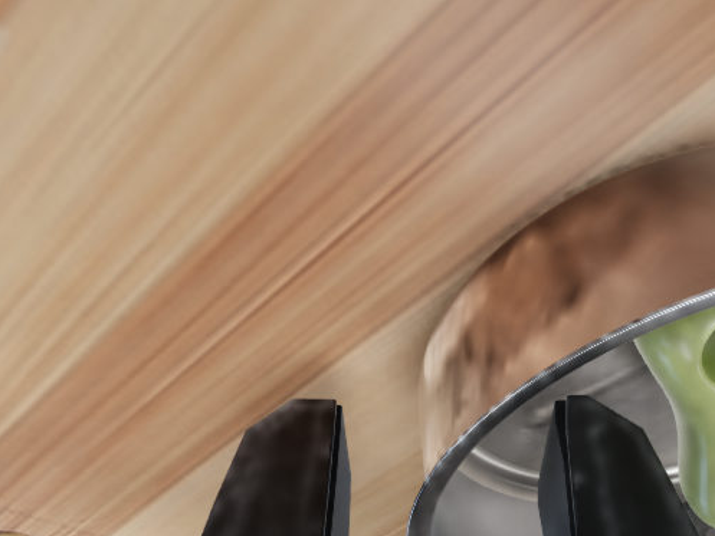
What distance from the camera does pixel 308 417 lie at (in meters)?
0.097

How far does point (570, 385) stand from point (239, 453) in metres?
0.061

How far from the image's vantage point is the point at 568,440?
0.091 m

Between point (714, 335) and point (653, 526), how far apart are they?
0.034 m

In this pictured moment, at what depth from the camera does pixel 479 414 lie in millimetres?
86

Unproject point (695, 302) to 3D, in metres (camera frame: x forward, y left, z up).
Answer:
(0.068, -0.033, -0.003)

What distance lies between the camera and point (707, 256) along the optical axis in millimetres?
75

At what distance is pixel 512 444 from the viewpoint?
0.135 meters

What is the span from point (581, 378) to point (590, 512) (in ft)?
0.141

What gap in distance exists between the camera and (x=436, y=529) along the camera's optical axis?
4.33 inches

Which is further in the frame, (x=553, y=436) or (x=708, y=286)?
(x=553, y=436)

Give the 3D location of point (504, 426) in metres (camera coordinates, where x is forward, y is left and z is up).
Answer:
(0.131, -0.027, -0.029)

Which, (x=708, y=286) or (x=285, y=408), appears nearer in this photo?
(x=708, y=286)

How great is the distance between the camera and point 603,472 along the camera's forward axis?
87 mm

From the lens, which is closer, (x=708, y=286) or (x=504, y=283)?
(x=708, y=286)

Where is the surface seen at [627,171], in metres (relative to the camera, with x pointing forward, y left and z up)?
(0.090, -0.034, 0.012)

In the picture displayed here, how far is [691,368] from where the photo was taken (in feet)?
0.295

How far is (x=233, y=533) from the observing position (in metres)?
0.085
